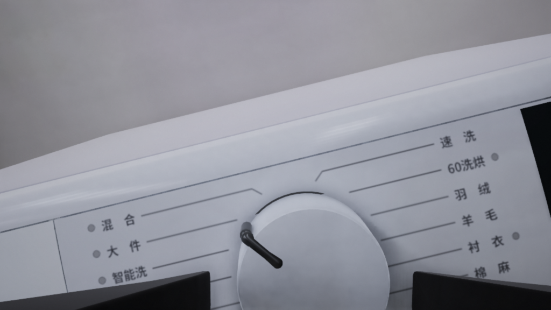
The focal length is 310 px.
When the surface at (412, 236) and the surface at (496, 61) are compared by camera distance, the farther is the surface at (496, 61).
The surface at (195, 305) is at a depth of 86 millimeters.
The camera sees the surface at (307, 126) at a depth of 131 millimeters.
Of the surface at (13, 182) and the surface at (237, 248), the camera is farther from the surface at (13, 182).
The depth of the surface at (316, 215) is 101 millimeters.
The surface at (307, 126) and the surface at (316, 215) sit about 43 millimeters from each other.
